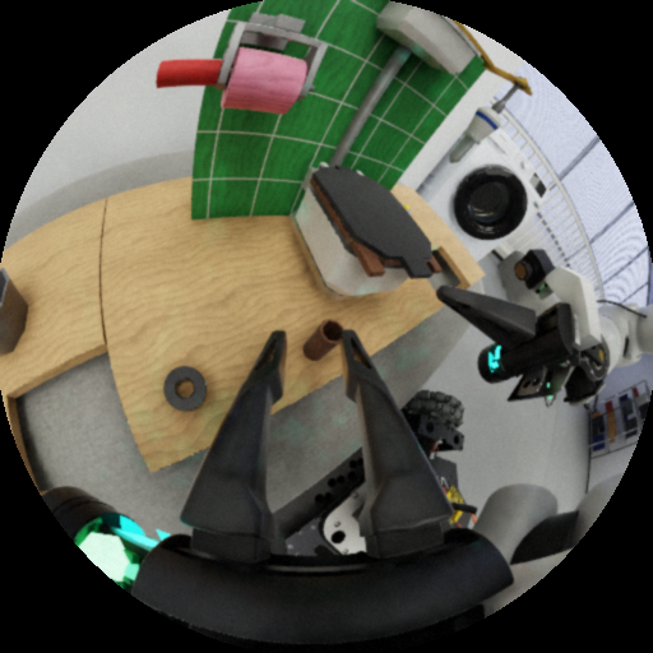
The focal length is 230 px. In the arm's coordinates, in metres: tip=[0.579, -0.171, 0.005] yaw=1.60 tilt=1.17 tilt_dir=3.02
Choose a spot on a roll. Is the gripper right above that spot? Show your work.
Roll: pixel (253, 92)
Spot straight below the gripper: (286, 367)
Gap right in the image: about -0.054 m
Gap up in the image: about 0.066 m
Image right, in the arm's axes = (cos(yaw), sin(yaw)) = (cos(1.60), sin(1.60)) = (-0.029, 1.000)
Image up, in the arm's axes = (-sin(yaw), cos(yaw)) = (-1.000, -0.029)
Move = gap right * image right + gap up * image up = -0.054 * (-0.029, 1.000) + 0.066 * (-1.000, -0.029) = (-0.064, -0.056) m
Goal = tip + move = (0.579, -0.171) + (-0.064, -0.056) = (0.515, -0.227) m
Distance to move = sqrt((-0.064)^2 + (-0.056)^2) = 0.085 m
Lined up (within 0.02 m)? 0.085 >= 0.02, so no
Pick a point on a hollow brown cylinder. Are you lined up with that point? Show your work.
Hollow brown cylinder: pixel (323, 338)
Spot straight below the gripper: (286, 367)
Gap right in the image: about 0.012 m
Gap up in the image: about 0.009 m
Image right, in the arm's axes = (cos(yaw), sin(yaw)) = (cos(1.60), sin(1.60)) = (-0.029, 1.000)
Image up, in the arm's axes = (-sin(yaw), cos(yaw)) = (-1.000, -0.029)
Move = gap right * image right + gap up * image up = 0.012 * (-0.029, 1.000) + 0.009 * (-1.000, -0.029) = (-0.009, 0.012) m
Goal = tip + move = (0.579, -0.171) + (-0.009, 0.012) = (0.570, -0.159) m
Distance to move = sqrt((-0.009)^2 + 0.012^2) = 0.015 m
Lined up (within 0.02 m)? 0.015 < 0.02, so yes
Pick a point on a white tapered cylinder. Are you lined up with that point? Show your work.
White tapered cylinder: pixel (481, 125)
Spot straight below the gripper: (286, 367)
Gap right in the image: about 0.082 m
Gap up in the image: about 0.128 m
Image right, in the arm's axes = (cos(yaw), sin(yaw)) = (cos(1.60), sin(1.60)) = (-0.029, 1.000)
Image up, in the arm's axes = (-sin(yaw), cos(yaw)) = (-1.000, -0.029)
Move = gap right * image right + gap up * image up = 0.082 * (-0.029, 1.000) + 0.128 * (-1.000, -0.029) = (-0.130, 0.078) m
Goal = tip + move = (0.579, -0.171) + (-0.130, 0.078) = (0.449, -0.093) m
Distance to move = sqrt((-0.130)^2 + 0.078^2) = 0.152 m
Lined up (within 0.02 m)? 0.152 >= 0.02, so no
